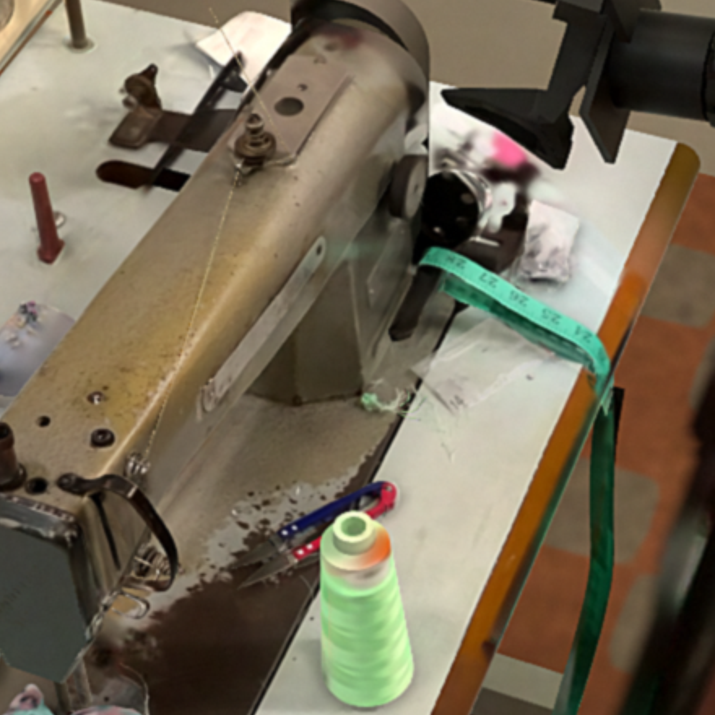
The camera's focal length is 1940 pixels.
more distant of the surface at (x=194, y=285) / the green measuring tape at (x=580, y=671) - The green measuring tape at (x=580, y=671).
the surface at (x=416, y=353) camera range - 4.4 feet.
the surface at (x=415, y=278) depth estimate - 4.3 feet.
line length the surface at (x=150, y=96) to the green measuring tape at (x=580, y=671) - 1.8 feet.
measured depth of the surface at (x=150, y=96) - 4.9 feet.
